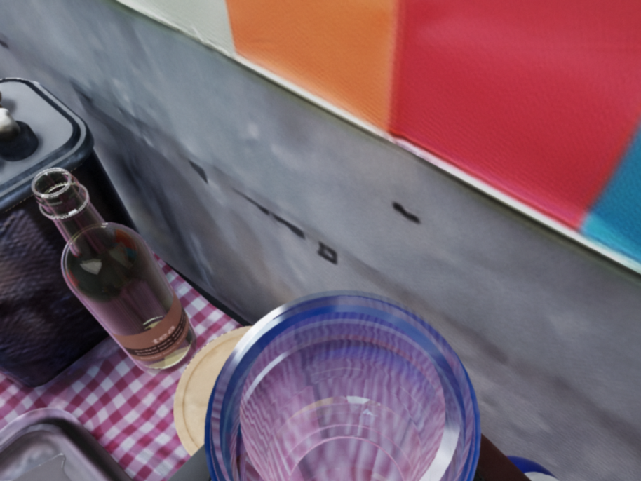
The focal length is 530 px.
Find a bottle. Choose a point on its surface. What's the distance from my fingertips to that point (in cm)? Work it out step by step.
Where the fingertips would meet: at (345, 443), depth ≈ 9.5 cm
Bottle: at (106, 284), depth ≈ 42.9 cm
Forward = object depth - fingertip depth = 42.9 - 9.5 = 33.4 cm
Right of the fingertips ≈ -20.3 cm
Down from the fingertips ≈ -1.9 cm
Total distance = √(forward² + right² + down²) = √(33.4² + (-20.3)² + (-1.9)²) = 39.1 cm
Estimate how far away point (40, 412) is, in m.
0.547
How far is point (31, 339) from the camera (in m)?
0.519
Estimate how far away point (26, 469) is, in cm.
51.9
